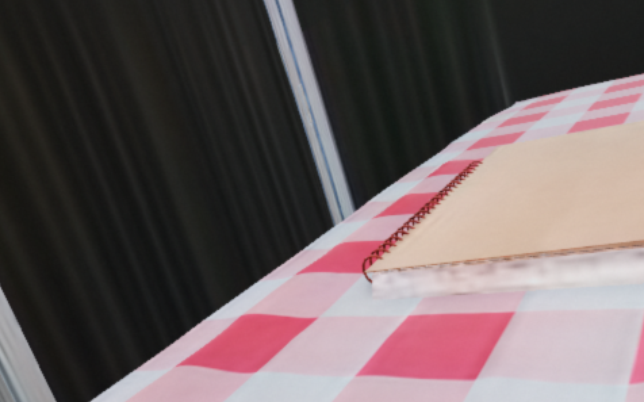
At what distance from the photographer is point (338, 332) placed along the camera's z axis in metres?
0.23

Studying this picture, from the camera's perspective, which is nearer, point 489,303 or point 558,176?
point 489,303

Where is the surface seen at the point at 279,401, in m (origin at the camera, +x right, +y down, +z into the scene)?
(-0.013, 0.062, 0.191)

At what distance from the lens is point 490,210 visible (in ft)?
0.90

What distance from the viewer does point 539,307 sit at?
195mm

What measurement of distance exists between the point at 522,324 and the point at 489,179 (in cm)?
15.6

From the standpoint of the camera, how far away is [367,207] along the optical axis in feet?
1.32

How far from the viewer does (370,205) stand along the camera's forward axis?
40.8 centimetres

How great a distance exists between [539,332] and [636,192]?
91 millimetres

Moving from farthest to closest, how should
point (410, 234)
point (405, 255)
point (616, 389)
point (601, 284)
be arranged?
point (410, 234) → point (405, 255) → point (601, 284) → point (616, 389)

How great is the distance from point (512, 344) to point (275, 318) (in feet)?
0.36

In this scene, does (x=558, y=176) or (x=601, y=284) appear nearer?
(x=601, y=284)

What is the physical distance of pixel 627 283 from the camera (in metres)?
0.19

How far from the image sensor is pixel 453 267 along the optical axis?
8.88 inches

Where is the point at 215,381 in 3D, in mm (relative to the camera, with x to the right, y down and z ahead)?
(-37, 63, 219)

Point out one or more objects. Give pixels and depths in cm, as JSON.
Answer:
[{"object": "brown spiral notebook", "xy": [589, 225], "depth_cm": 21.6}]

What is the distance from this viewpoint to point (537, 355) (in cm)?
16.7

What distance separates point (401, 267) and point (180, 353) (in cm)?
9.7
